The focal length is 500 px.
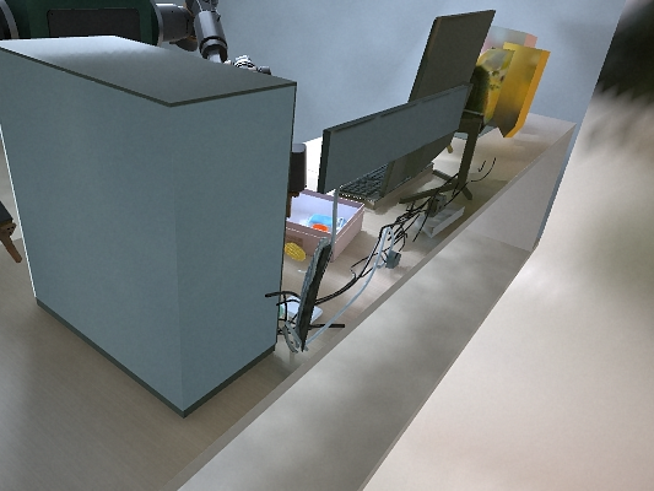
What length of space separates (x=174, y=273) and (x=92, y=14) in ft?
2.617

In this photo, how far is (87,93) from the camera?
1.843 feet

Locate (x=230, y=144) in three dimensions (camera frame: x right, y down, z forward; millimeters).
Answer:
(-111, -116, 574)

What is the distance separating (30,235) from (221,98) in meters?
0.461

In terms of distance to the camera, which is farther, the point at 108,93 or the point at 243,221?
the point at 243,221

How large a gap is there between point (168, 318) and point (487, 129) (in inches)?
78.47

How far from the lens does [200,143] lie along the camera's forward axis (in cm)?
53.6

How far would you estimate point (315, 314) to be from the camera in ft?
3.048

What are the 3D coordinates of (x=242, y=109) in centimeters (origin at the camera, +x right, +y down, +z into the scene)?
(-9.6, -15.4, 57.1)

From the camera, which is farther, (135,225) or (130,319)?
(130,319)

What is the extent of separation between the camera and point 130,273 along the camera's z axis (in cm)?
64.2

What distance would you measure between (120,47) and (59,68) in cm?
17.1

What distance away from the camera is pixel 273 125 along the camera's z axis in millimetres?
626

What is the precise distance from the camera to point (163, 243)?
0.574 m

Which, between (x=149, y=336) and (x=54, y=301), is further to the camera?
(x=54, y=301)

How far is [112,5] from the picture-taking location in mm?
1114

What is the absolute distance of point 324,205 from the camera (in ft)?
4.245
